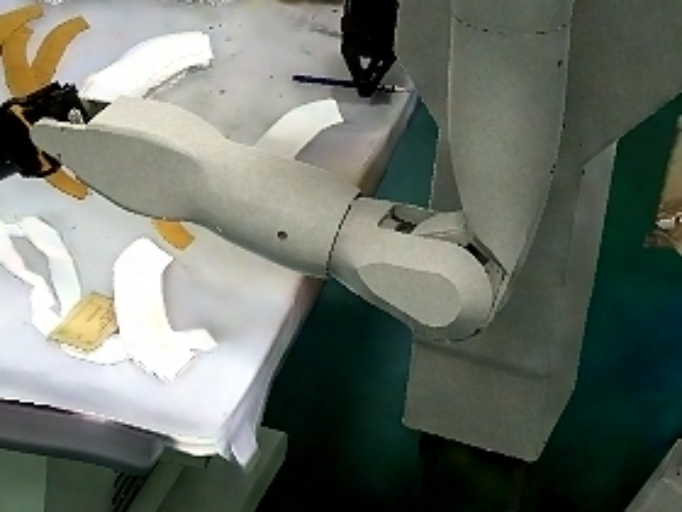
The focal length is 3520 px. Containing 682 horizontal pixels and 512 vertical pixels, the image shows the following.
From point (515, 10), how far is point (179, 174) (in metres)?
0.410

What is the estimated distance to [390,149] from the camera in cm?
416.6

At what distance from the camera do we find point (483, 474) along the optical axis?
3.889m

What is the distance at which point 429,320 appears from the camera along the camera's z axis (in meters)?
3.460

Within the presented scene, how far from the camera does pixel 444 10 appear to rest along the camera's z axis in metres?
3.571

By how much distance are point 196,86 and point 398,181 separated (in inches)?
55.94

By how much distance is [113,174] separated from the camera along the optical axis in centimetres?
353.4

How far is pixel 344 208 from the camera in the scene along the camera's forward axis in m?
3.485

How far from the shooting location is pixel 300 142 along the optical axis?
13.423 ft

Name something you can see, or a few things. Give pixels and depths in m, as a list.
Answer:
- white strip (1, 242): 3.856 m

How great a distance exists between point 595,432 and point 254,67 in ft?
3.471

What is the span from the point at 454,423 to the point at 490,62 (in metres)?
0.620

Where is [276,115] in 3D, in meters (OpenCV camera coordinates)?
(-0.076, -0.165, 4.139)

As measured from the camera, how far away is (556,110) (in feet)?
11.096

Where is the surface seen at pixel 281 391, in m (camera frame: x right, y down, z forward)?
(-0.086, 0.194, 5.058)
